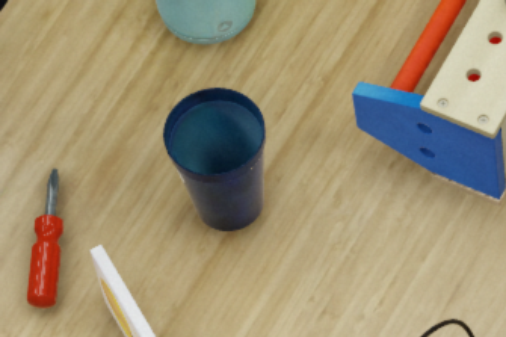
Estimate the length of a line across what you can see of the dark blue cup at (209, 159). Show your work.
True size ≈ 8.0 cm
Edges: (171, 159), (264, 159)
Size in pixels = 264 - 171 = 93 px
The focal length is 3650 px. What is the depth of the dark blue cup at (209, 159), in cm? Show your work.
Distance from the camera = focal length · true size / size in pixels = 3650 · 8.0 / 93 = 314.0 cm
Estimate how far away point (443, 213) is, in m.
3.128
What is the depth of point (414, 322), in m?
3.081
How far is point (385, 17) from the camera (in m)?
3.221
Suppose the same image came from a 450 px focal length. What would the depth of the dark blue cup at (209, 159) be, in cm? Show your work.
Distance from the camera = focal length · true size / size in pixels = 450 · 8.0 / 93 = 38.7 cm
